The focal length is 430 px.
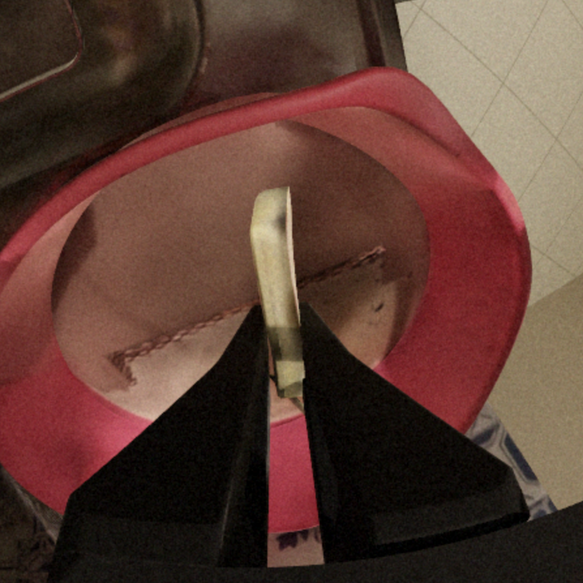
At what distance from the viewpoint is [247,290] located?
272mm

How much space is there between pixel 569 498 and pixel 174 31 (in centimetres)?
184.4

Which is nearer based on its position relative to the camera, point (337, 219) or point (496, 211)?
point (496, 211)

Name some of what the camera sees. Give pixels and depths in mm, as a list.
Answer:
- cream handled utensil [265,258]: 83 mm

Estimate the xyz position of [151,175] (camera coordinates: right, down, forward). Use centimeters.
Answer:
(-7.2, -5.8, 20.9)

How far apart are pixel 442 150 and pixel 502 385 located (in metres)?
1.877

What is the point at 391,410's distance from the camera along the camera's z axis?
6.1 centimetres

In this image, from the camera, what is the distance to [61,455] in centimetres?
23.9

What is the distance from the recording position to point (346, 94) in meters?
0.131

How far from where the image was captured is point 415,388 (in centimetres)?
33.4

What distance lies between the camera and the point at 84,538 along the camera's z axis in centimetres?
3.9

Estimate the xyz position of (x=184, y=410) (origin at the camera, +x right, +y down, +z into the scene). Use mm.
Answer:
(-16, 19, 64)

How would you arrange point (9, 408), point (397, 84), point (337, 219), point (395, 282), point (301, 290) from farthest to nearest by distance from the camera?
point (395, 282) → point (301, 290) → point (337, 219) → point (9, 408) → point (397, 84)

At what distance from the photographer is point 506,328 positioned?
10.40 inches

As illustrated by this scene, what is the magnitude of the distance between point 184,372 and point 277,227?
246 millimetres

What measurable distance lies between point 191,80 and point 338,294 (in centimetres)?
17.1

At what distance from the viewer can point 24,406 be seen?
203 mm

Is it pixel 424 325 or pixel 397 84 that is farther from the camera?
pixel 424 325
